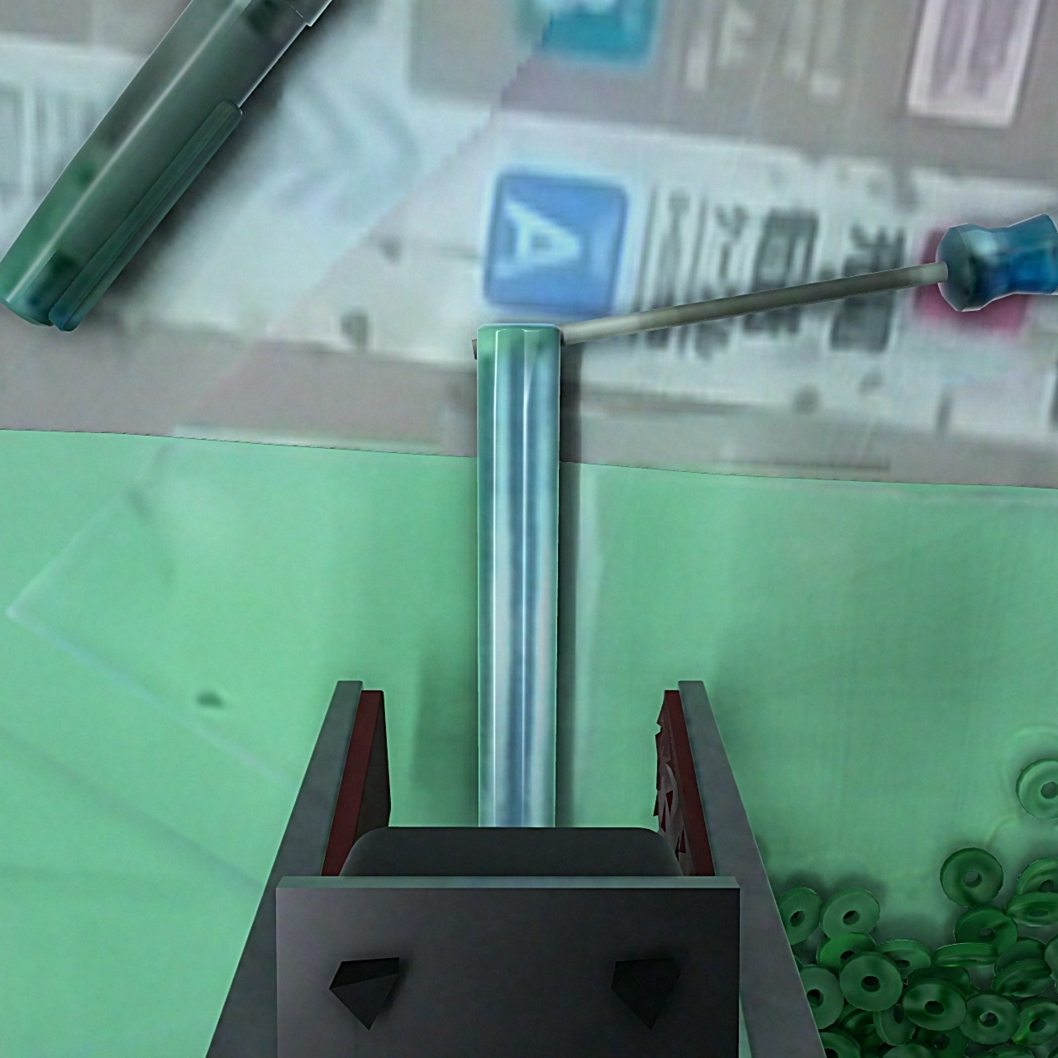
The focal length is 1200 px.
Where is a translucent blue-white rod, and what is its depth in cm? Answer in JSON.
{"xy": [512, 688], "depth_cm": 18.2}
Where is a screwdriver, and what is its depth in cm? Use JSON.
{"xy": [1020, 252], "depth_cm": 16.7}
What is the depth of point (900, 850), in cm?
19.9
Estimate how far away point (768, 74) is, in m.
0.173
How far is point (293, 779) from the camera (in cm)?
19.7
